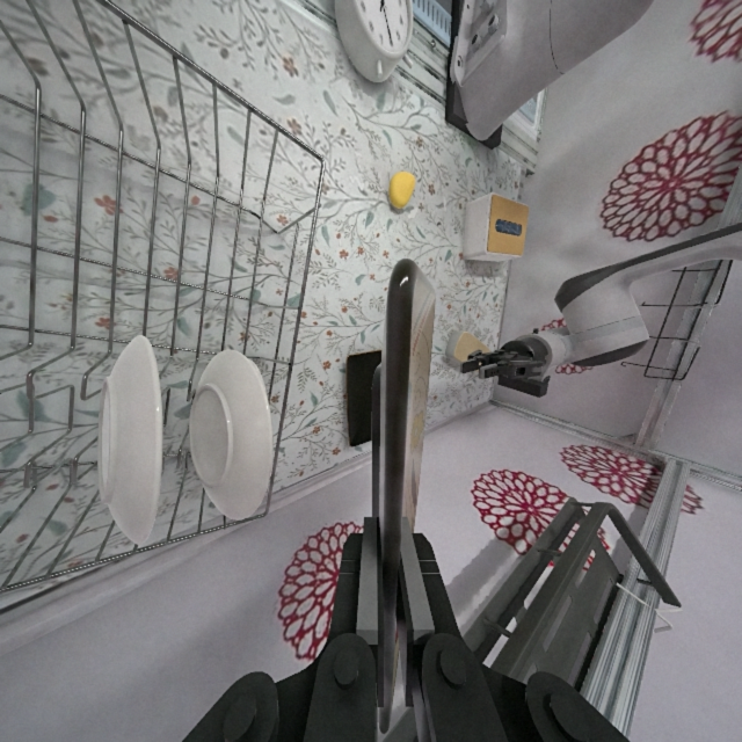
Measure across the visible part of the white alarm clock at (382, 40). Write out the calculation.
Real span ~ 10.0 cm
Opposite edges: (342, 41), (410, 40)
Span in pixels = sqrt((410 - 342)**2 + (41 - 40)**2) = 68 px
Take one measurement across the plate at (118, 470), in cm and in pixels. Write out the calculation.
Real span ~ 16.9 cm
Opposite edges: (129, 342), (129, 539)
Span in pixels = 539 - 342 = 197 px
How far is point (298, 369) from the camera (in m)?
0.384
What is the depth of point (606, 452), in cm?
56.5
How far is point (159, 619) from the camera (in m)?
0.287
